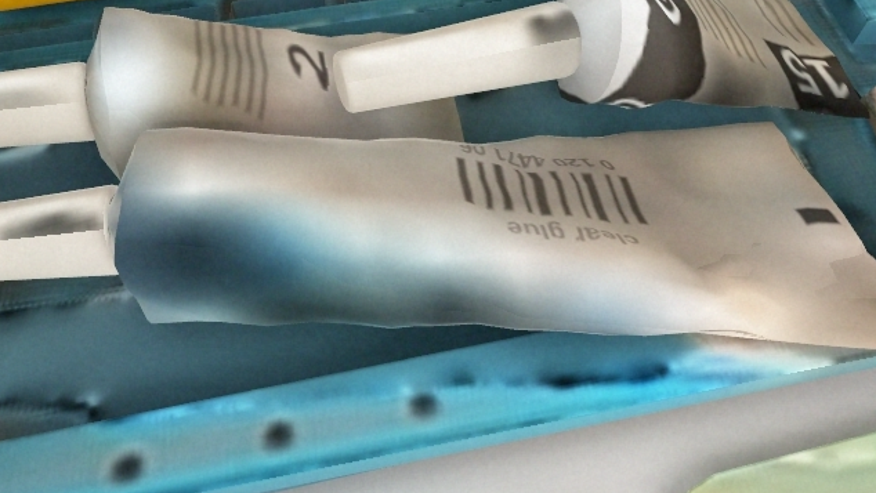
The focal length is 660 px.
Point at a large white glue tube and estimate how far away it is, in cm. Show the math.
Pixel: (488, 245)
Edges: (107, 209), (857, 237)
Apparent size = √((857 - 107)² + (237 - 209)²) = 751 px
Physical size ≈ 8.3 cm
Depth = focal length · physical size / apparent size = 660 · 8.3 / 751 = 7.3 cm
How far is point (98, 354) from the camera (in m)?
0.077
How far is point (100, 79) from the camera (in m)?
0.075
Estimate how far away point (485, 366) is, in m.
0.071
